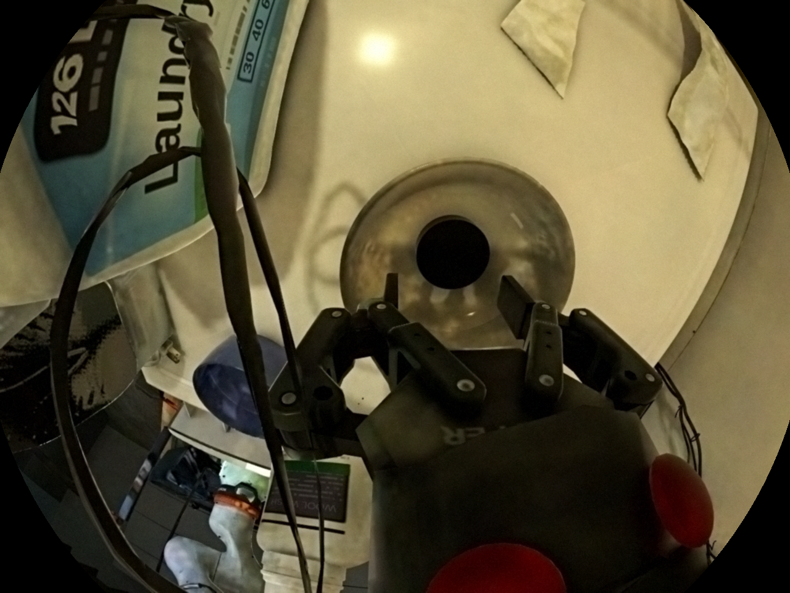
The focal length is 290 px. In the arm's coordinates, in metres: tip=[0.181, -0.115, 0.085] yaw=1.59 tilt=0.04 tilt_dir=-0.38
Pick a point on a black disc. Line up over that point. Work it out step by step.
Black disc: at (442, 259)
Going straight down, the gripper lands at: (445, 272)
Offset right in the image ≈ -0.003 m
Offset up in the image ≈ 0.009 m
Image right, in the arm's axes = (cos(yaw), sin(yaw)) = (cos(1.59), sin(1.59)) = (-0.019, 1.000)
Image up, in the arm's axes = (-sin(yaw), cos(yaw)) = (-1.000, -0.019)
Move = offset right · image right + offset up · image up = -0.003 · (-0.019, 1.000) + 0.009 · (-1.000, -0.019) = (-0.009, -0.003) m
Target = tip + move = (0.181, -0.115) + (-0.009, -0.003) = (0.172, -0.118) m
Length of the move = √((-0.009)² + (-0.003)²) = 0.009 m
Lined up before the move (within 0.02 m)? 0.009 < 0.02, so yes
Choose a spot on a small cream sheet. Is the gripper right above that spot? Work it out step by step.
Small cream sheet: at (552, 55)
Going straight down, the gripper lands at: (445, 272)
Offset right in the image ≈ 0.065 m
Offset up in the image ≈ 0.156 m
Image right, in the arm's axes = (cos(yaw), sin(yaw)) = (cos(1.59), sin(1.59)) = (-0.019, 1.000)
Image up, in the arm's axes = (-sin(yaw), cos(yaw)) = (-1.000, -0.019)
Move = offset right · image right + offset up · image up = 0.065 · (-0.019, 1.000) + 0.156 · (-1.000, -0.019) = (-0.157, 0.062) m
Target = tip + move = (0.181, -0.115) + (-0.157, 0.062) = (0.024, -0.053) m
Length of the move = √((-0.157)² + 0.062²) = 0.169 m
Lined up (within 0.02 m)? 0.169 ≥ 0.02, so no
